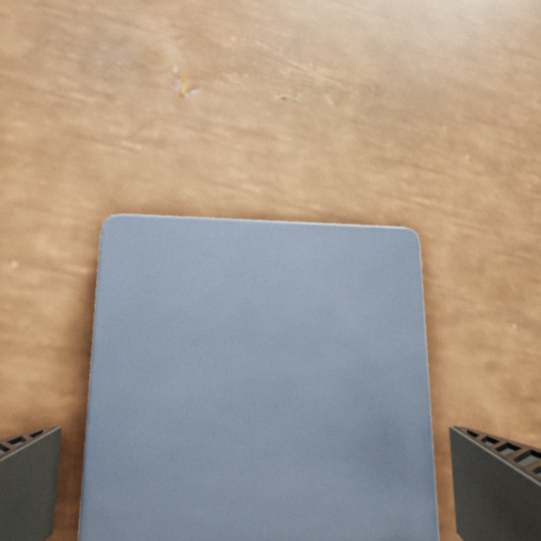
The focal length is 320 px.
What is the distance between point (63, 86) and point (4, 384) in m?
0.100

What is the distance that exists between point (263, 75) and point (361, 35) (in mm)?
48

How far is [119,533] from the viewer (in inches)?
3.34

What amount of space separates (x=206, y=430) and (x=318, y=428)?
3.3 centimetres

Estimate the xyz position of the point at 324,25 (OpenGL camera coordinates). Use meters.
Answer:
(0.022, 0.101, -0.132)

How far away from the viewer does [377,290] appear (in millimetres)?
106

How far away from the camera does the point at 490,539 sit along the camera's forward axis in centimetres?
7.3

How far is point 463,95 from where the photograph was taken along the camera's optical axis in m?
0.139

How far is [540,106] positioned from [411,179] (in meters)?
0.078

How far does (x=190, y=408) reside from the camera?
92mm

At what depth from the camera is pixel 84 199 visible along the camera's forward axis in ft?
0.354

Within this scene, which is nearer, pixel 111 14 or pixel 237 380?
pixel 237 380

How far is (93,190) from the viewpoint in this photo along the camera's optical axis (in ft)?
0.356

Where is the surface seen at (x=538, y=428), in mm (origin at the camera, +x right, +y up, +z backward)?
(104, -61, -124)

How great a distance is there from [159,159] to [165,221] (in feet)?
0.099

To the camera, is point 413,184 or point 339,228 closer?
point 339,228

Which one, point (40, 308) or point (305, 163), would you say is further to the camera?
point (305, 163)

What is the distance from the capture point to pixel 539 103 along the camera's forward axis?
14.5cm

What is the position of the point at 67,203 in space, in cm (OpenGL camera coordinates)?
(-6.8, 2.2, -10.7)

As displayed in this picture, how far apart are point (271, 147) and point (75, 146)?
0.224ft

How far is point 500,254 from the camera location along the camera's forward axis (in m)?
0.131
